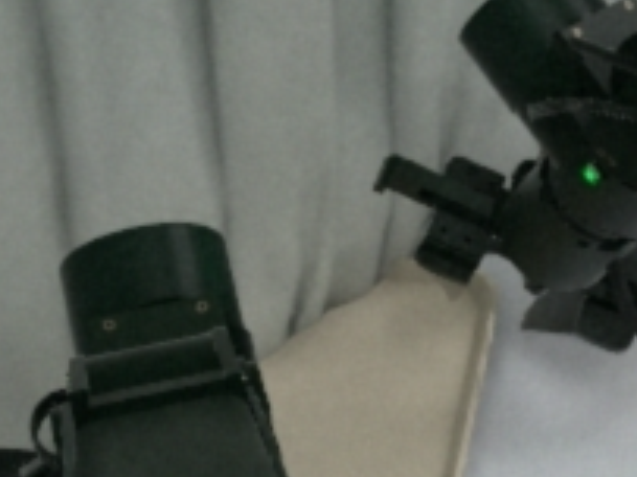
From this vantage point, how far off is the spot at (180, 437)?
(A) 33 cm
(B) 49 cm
B
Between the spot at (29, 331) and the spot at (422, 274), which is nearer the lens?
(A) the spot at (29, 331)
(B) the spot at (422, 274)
A
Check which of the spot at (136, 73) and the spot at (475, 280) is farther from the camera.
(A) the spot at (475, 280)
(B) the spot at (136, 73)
A
